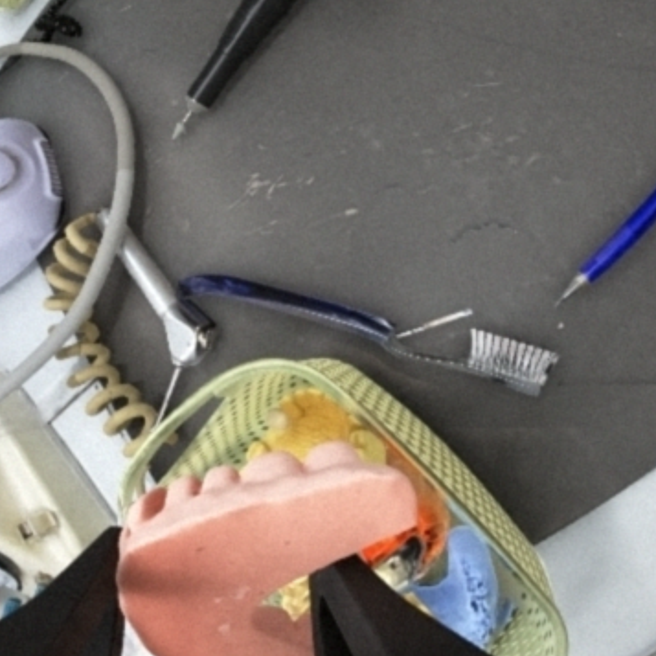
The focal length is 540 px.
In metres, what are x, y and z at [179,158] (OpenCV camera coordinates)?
(-0.083, -0.100, 0.294)

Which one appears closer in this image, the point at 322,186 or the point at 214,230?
the point at 322,186

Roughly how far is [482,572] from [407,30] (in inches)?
10.09

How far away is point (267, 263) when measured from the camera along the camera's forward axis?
0.905ft

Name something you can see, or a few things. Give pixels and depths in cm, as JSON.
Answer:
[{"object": "pink dental cast", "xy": [226, 565], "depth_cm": 8.2}]

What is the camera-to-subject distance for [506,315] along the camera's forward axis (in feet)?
0.772

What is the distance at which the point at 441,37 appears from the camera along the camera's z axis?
240 mm

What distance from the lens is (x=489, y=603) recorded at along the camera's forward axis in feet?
0.693

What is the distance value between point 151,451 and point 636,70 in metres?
0.269

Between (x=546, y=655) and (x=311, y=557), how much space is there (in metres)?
0.140

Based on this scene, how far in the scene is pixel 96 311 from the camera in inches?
12.53

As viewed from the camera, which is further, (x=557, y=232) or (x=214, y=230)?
(x=214, y=230)

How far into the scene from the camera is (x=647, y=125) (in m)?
0.209

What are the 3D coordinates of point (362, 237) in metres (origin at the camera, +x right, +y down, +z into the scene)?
(0.018, -0.043, 0.258)

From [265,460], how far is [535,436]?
177mm

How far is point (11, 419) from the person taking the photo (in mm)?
323

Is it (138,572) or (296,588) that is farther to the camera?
(296,588)

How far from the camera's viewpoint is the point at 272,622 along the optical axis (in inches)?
4.16
